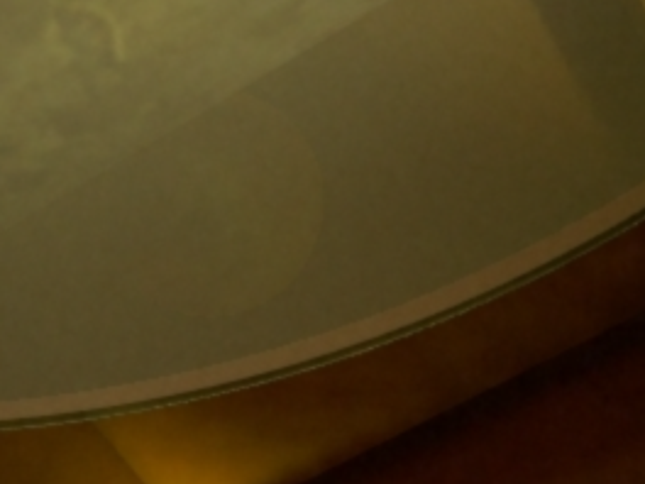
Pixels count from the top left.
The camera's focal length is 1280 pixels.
How far does the spot at (291, 394) lie from the point of view of this shot? Answer in inches. Answer in a sentence.
The distance from the camera to the spot at (291, 394) is 18.3 inches.
Report the depth value at the spot at (52, 458). Answer in inches. Answer in a sentence.
The spot at (52, 458) sits 17.1 inches from the camera.
Find the real distance, not the image one, between the spot at (377, 414) and the spot at (355, 363). Answer in inches. Answer in a sentence.
The distance of the spot at (377, 414) from the spot at (355, 363) is about 0.9 inches.
How far is the spot at (612, 338) to the spot at (453, 458)? Answer in inches. Answer in a sentence.
A straight line from the spot at (612, 338) to the spot at (453, 458) would be 2.8 inches long.
